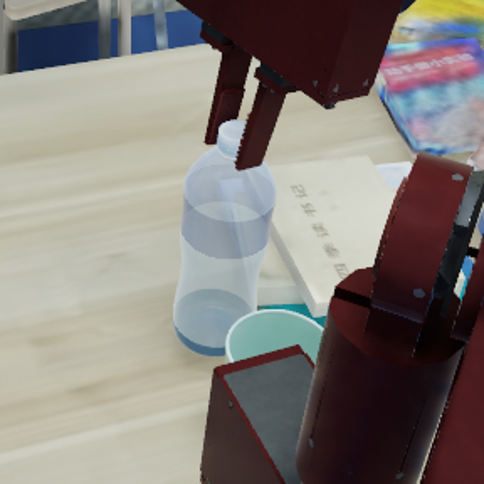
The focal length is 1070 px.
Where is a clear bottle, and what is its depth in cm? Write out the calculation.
Position in the image: (239, 229)
Edge pixels: (180, 245), (263, 259)
Size in pixels = sqrt((263 - 180)^2 + (259 - 245)^2) = 84 px
Actual size: about 6.3 cm
Depth = focal length * actual size / size in pixels = 1070 * 6.3 / 84 = 80.2 cm
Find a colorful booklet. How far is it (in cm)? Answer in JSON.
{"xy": [441, 76], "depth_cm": 119.7}
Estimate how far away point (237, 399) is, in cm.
46.2
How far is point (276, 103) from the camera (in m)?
0.725
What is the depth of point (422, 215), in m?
0.311
